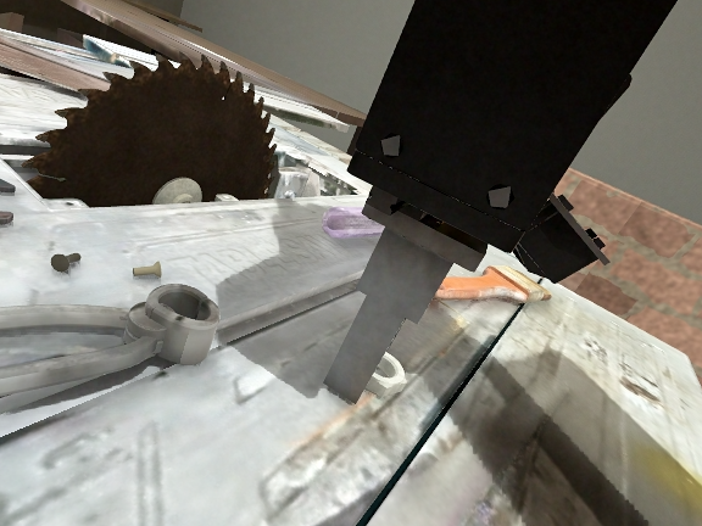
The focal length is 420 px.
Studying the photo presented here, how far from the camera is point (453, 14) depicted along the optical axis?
0.286ft

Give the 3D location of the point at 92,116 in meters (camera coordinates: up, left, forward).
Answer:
(0.100, 0.177, 0.275)

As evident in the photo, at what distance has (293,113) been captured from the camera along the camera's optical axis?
94.3 centimetres

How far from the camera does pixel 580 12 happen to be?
0.265 feet

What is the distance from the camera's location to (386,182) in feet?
0.330

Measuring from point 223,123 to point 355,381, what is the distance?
29.0 centimetres

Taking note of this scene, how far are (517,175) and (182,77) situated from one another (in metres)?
0.304

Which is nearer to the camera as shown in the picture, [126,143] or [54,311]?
[54,311]

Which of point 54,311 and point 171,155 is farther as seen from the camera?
point 171,155

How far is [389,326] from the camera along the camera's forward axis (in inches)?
6.22

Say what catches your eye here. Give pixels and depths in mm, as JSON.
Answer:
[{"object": "orange handled paint brush", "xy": [485, 286], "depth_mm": 342}, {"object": "dark circular saw blade", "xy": [180, 126], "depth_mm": 337}]

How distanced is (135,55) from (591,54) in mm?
847

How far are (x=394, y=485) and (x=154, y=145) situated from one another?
11.80 inches

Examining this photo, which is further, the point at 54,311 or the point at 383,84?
the point at 54,311

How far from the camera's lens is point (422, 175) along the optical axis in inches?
3.85

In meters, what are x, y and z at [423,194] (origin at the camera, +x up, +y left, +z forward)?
(0.016, -0.016, 0.098)

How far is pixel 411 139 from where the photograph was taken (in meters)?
0.097

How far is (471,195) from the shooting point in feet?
0.313
